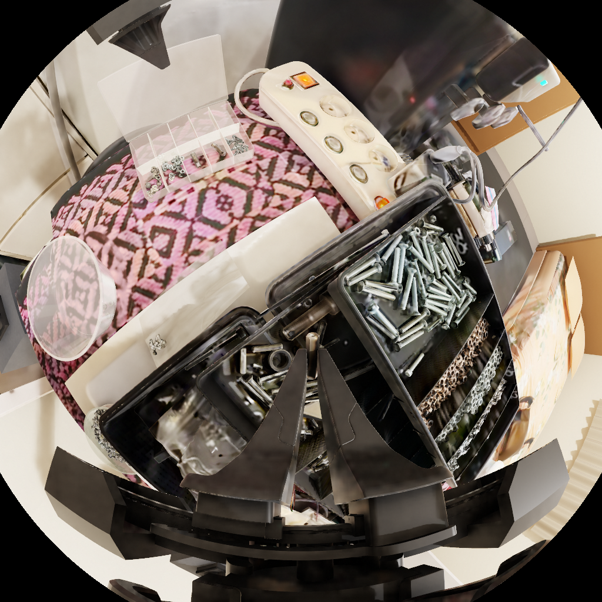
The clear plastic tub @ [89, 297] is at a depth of 20 cm.
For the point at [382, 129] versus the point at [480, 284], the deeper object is the point at [382, 129].
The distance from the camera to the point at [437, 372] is 15 cm.
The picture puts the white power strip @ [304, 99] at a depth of 21 cm.
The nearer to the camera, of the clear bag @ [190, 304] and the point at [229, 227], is the clear bag @ [190, 304].
